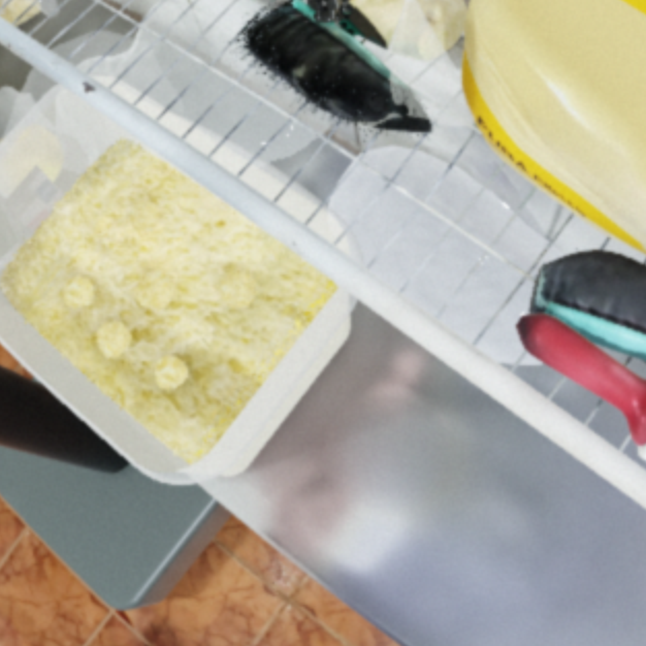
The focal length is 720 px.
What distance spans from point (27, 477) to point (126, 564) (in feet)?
1.07

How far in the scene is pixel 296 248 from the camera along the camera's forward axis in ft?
1.77

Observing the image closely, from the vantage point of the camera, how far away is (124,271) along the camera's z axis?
905 mm

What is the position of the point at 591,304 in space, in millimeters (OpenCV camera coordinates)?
(187, -13, 481)

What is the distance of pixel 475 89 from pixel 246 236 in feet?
1.48

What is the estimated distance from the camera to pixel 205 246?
35.63 inches

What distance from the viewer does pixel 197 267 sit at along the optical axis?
898mm

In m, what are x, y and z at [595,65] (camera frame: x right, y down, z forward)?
(0.163, -0.157, 0.397)

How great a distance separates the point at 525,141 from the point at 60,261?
665 mm

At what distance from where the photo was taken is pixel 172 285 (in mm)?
877

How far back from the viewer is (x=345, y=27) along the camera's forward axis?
0.57 meters

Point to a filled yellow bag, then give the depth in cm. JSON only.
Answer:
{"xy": [430, 1], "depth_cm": 56.3}

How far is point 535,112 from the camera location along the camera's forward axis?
45.8 cm

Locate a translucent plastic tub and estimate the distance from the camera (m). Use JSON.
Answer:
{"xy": [50, 137], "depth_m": 0.855}

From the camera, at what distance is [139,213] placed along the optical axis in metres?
0.90

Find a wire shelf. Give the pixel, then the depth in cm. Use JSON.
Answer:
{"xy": [525, 395], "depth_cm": 48.3}
